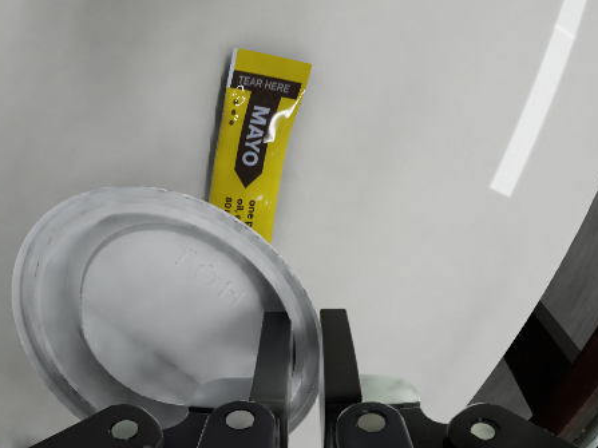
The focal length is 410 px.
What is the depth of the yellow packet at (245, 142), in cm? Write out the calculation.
Physical size ≈ 2.7 cm
Edge pixels: (218, 136), (286, 152)
Size in the image = √((286 - 218)² + (152 - 136)²) = 70 px
Depth = focal length · physical size / size in the image = 410 · 2.7 / 70 = 15.8 cm
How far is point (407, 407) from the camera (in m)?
0.071
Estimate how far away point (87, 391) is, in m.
0.111
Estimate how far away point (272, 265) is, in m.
0.096
